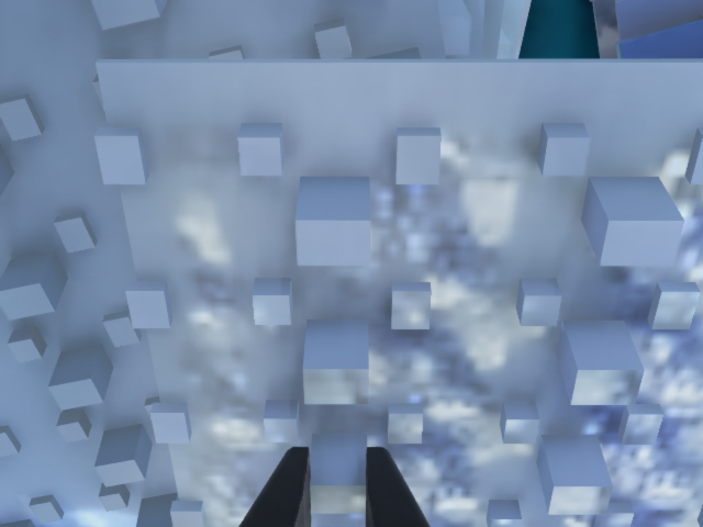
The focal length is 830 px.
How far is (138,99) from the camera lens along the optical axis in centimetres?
10.4

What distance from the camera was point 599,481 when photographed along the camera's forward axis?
0.428 feet

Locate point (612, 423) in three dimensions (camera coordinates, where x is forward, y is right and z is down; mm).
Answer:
(137, 43, 26)

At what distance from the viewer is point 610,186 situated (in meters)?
0.108

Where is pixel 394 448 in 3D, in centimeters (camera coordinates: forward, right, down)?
(14.1, 0.7, 3.1)

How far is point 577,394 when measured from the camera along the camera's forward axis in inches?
4.65

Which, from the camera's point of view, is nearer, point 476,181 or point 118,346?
point 476,181

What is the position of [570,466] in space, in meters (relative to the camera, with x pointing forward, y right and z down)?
(0.133, 0.035, 0.032)

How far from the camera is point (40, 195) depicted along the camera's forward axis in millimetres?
156

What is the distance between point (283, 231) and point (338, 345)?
0.018 m

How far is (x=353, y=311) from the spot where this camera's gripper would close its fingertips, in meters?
0.028

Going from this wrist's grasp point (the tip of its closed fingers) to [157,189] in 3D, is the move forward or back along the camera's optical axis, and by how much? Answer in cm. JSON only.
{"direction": "back", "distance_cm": 2.1}

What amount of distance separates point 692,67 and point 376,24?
5.6cm

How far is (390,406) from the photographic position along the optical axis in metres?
0.134

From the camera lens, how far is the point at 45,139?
14.9 centimetres

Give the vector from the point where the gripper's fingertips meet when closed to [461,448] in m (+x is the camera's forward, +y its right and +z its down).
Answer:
(0.008, 0.021, -0.003)

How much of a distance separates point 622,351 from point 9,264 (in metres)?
0.115

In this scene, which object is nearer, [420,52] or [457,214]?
[457,214]

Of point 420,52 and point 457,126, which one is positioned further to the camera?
point 420,52

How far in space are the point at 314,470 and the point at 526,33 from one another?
0.131m

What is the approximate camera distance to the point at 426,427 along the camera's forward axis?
13.8 centimetres

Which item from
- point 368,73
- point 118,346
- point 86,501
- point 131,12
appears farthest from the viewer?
point 86,501

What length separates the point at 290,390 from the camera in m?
0.133

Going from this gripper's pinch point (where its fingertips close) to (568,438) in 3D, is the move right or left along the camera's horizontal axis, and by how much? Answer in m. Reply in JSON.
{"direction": "right", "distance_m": 0.038}

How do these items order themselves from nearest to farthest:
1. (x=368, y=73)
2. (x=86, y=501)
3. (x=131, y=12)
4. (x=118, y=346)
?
(x=368, y=73), (x=131, y=12), (x=118, y=346), (x=86, y=501)

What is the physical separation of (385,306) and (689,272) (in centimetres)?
4.4

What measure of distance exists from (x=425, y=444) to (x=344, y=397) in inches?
1.08
